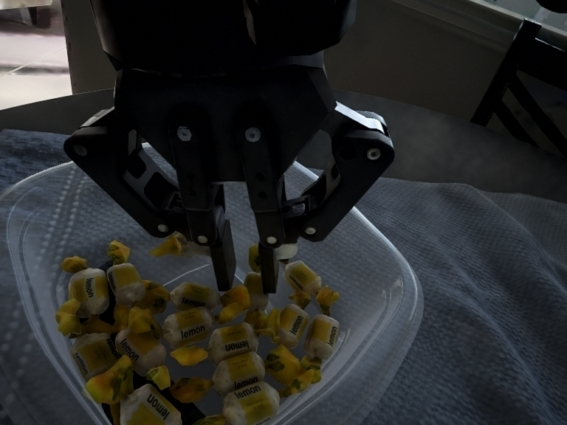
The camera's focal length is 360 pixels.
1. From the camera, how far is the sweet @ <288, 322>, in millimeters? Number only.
190
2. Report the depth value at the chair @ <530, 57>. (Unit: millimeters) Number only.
580
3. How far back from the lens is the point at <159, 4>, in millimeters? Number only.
89
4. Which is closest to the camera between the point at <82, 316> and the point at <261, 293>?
point at <82, 316>
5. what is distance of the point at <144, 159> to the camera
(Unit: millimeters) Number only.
171
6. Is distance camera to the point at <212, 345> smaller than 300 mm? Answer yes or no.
yes
